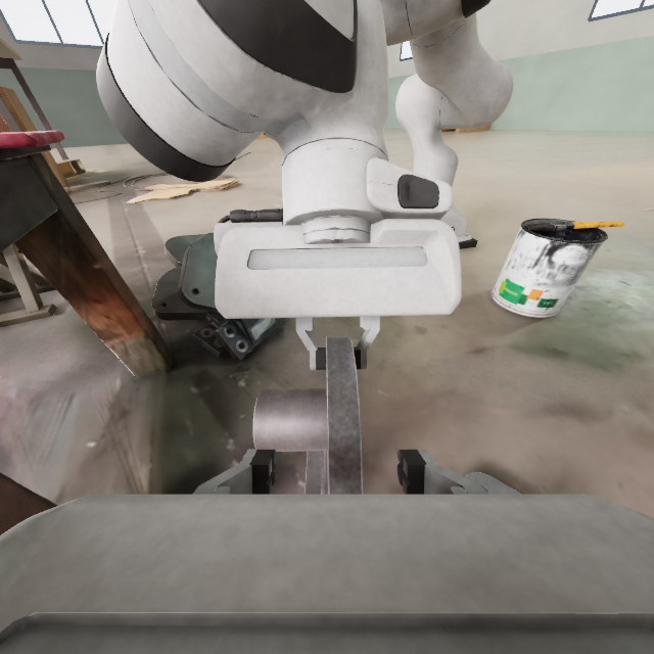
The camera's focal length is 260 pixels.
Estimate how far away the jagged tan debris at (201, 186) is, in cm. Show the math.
True span ≈ 53.0 cm
Edge pixels: (146, 193), (236, 182)
Apparent span = √((236 − 146)² + (193 − 182)²) = 91 px
Distance = focal length × true span / apparent span = 260 × 53.0 / 91 = 151.4 cm
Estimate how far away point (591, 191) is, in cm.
128.4
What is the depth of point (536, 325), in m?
0.50
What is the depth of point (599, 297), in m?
0.57
